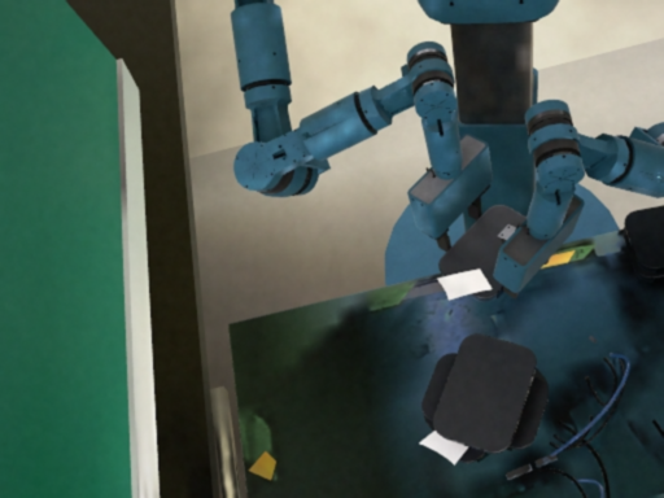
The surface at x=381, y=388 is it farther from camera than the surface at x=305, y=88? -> no
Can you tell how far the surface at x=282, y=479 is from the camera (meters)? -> 1.30
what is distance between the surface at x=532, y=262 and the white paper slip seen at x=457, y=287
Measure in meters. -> 0.19
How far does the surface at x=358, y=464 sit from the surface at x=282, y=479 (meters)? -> 0.12
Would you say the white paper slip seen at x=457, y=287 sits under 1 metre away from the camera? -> no
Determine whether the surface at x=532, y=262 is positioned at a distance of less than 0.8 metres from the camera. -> no
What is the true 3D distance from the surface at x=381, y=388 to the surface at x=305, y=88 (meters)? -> 1.64
